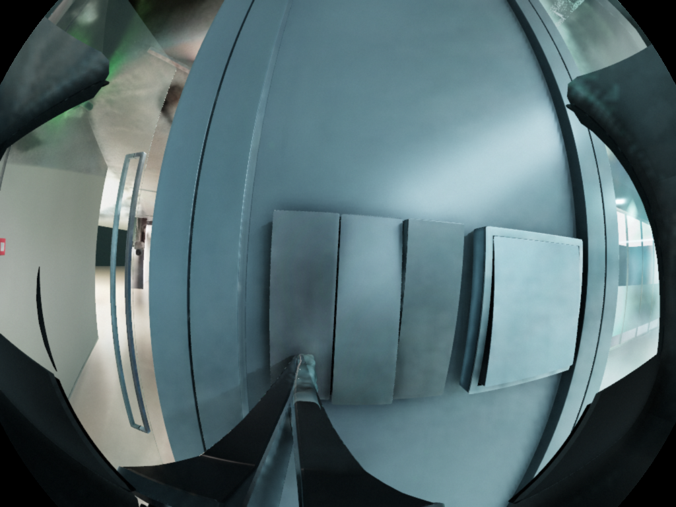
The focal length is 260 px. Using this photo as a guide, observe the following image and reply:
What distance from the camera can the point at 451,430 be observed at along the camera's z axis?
0.118 metres

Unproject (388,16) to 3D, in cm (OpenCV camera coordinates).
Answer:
(3.5, -16.7, 12.7)

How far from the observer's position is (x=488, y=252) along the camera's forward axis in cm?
11.0

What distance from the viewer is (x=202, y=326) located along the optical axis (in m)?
0.105

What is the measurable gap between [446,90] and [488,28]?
106mm

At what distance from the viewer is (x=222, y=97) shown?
0.109m

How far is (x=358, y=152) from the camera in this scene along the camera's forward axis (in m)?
0.121

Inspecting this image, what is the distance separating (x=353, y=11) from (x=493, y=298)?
0.201 m

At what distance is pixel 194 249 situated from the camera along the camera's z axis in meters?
0.106

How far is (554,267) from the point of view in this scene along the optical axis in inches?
4.37

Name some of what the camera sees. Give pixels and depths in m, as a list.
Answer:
- wide rocker (529,286): 0.109 m

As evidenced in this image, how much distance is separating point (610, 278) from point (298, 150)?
0.757 ft

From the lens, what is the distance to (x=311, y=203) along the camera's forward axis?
4.70 inches

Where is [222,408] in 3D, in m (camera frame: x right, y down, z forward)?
(-0.056, 0.076, 0.103)

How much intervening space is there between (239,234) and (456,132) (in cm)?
12.5
